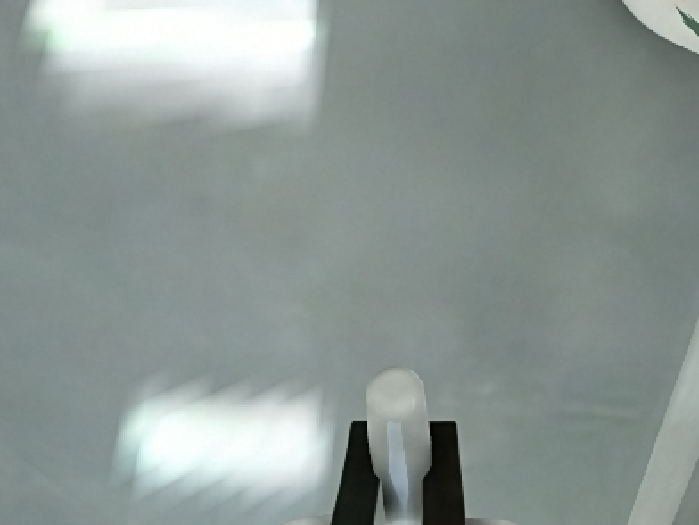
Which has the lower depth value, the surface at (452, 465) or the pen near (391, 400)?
The pen near (391, 400) sits closer.
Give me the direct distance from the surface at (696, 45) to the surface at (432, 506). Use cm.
Somewhere around 14.6 cm.
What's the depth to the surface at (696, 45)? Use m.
Estimated at 0.164 m.
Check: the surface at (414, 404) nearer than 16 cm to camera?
yes
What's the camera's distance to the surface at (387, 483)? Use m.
Somewhere near 0.109 m.
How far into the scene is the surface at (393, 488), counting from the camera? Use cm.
I'd estimate 11.0 cm.
